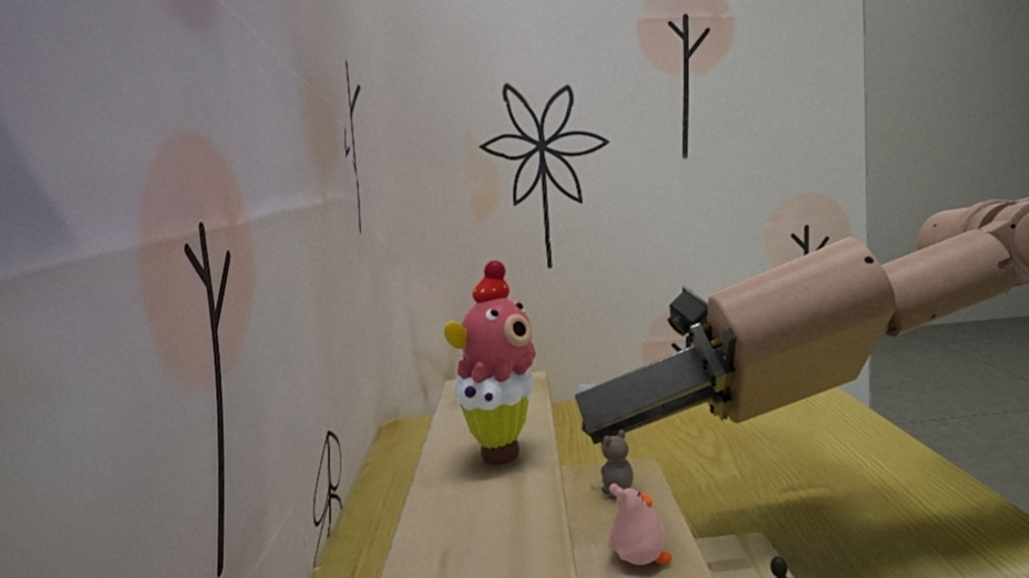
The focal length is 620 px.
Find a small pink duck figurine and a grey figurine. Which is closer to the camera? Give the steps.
Small pink duck figurine: pixel (642, 533), depth ≈ 27.9 cm
Grey figurine: pixel (615, 468), depth ≈ 33.9 cm
Compare the depths: 27.9 < 33.9
Closer: small pink duck figurine
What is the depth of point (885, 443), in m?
0.602
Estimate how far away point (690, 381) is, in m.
0.398
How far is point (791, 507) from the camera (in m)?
0.505
